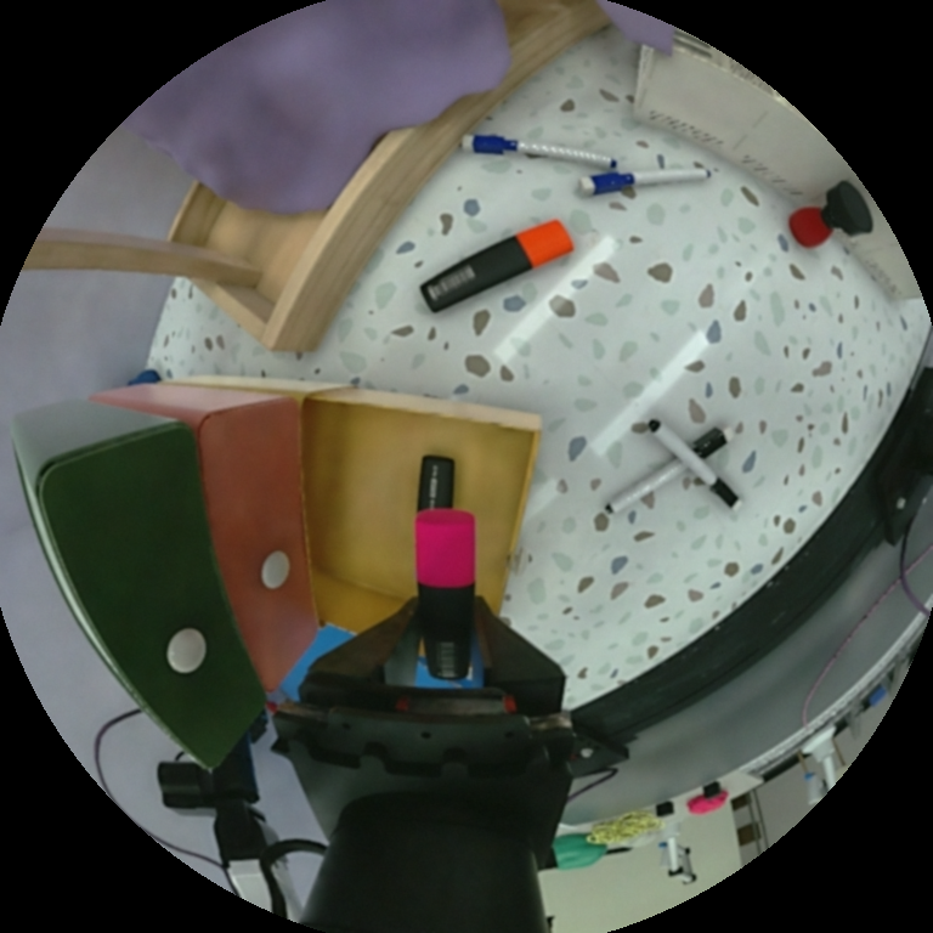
[request] need to line up on the orange capped black highlighter @ (484, 276), how much each way
I need it in cm. A rough figure will do. Tell me briefly.
[reply] Adjust 2 cm right and 20 cm up.
[request] Suppose you drive the end effector forward by 2.6 cm. Would you still come up short of the black capped white marker @ (616, 503)?
[reply] yes
[request] In the approach direction, what's the distance between the fingertips and the orange capped black highlighter @ (484, 276), in cm? A rough figure will do. Tell me briefly.
[reply] Looks like 2 cm.
[request] Horizontal and vertical move so the jaws point at the black capped white marker @ (616, 503), in cm? A rough figure will do. Tell me briefly.
[reply] You'd go 12 cm right and 6 cm up.
